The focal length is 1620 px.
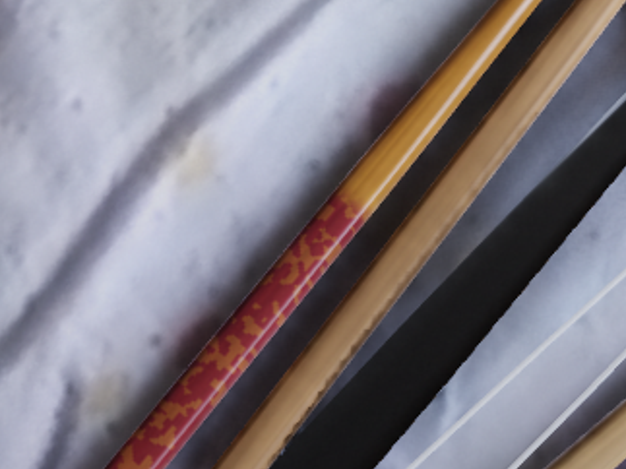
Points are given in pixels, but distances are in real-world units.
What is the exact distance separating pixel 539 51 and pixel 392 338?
57 millimetres

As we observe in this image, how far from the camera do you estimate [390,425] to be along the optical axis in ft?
0.867

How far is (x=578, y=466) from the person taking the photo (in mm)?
261

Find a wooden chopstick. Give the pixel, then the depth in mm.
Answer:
[605,442], 262 mm

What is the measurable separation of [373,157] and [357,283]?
2.2cm

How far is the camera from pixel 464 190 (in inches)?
10.75

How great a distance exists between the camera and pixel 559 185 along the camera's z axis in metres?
0.268

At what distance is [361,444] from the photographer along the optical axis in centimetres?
26.4

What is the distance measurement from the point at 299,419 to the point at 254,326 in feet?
0.056

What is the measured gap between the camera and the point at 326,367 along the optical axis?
26.7cm

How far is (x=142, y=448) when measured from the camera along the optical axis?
0.265 m

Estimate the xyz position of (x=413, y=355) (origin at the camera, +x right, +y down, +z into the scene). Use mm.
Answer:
(16, 20, 265)

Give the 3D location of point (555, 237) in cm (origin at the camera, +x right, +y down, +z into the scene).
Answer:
(4.0, 0.1, 26.7)

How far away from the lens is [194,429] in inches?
10.58

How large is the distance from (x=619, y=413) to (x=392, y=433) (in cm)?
3.7
